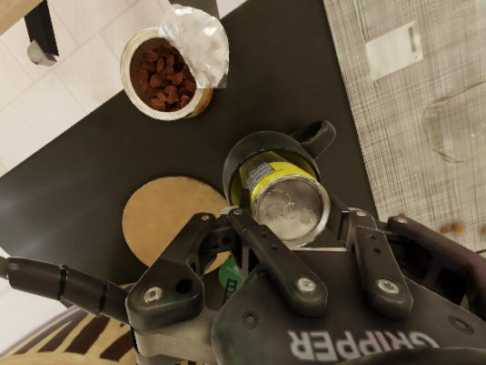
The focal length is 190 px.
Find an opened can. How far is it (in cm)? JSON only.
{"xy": [209, 63], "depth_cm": 18.3}
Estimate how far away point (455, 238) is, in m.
0.309
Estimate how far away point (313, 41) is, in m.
0.236
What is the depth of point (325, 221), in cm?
13.4
